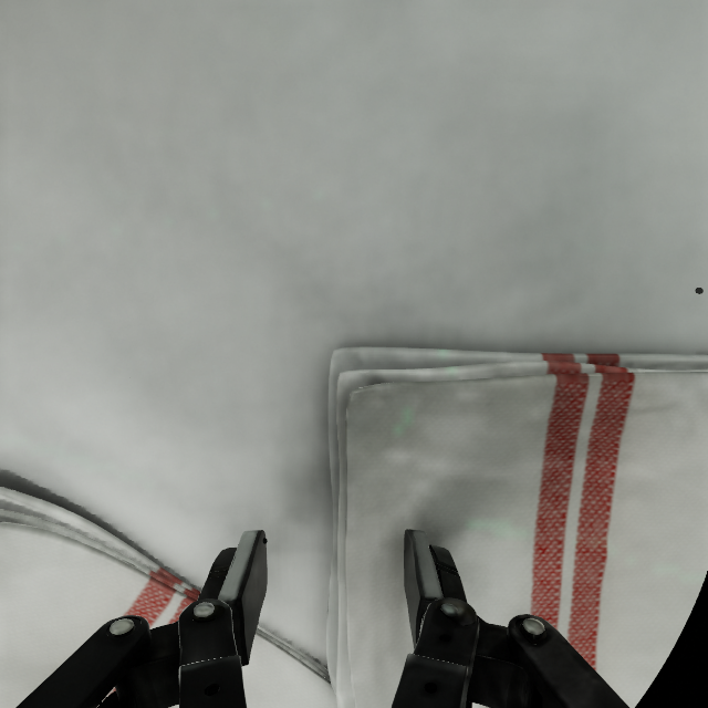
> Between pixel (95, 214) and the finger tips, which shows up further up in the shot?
Pixel (95, 214) is further up in the shot.
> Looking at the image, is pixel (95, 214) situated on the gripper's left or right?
That's left.
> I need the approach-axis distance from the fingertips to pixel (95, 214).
1.3 cm more.
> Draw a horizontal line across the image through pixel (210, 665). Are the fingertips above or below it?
In the image, the fingertips are above pixel (210, 665).
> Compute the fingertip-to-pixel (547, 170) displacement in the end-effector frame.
Looks like 6.5 cm to the right, 12.1 cm up and 1.1 cm forward.
